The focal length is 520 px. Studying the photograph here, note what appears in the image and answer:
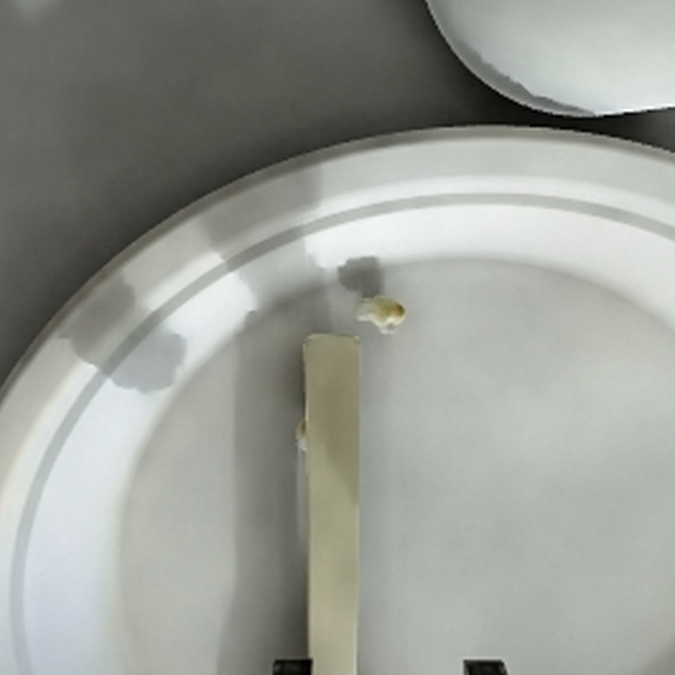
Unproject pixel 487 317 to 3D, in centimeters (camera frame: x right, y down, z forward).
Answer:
(3.4, -0.7, 12.2)

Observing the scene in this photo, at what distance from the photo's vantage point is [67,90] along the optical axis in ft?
0.337

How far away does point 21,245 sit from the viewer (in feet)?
0.371

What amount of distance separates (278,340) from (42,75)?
7.7cm

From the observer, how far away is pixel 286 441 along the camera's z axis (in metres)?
0.130

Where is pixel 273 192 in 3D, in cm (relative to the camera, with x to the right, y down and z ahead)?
(-1.2, -2.8, 9.2)

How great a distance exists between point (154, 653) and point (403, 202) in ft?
0.425

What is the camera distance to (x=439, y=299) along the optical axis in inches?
4.72

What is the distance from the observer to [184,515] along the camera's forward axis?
0.135 metres

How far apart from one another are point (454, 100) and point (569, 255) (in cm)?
4.3

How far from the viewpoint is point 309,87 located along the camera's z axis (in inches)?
4.13

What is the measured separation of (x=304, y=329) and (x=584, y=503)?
0.082 meters

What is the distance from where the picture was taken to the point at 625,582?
0.146 meters

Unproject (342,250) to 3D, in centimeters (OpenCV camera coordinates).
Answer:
(0.1, -2.0, 11.0)

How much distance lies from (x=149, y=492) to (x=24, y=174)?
0.079m

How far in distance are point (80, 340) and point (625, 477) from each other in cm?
12.9

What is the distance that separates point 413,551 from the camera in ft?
0.461

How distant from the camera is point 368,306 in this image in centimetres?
11.2
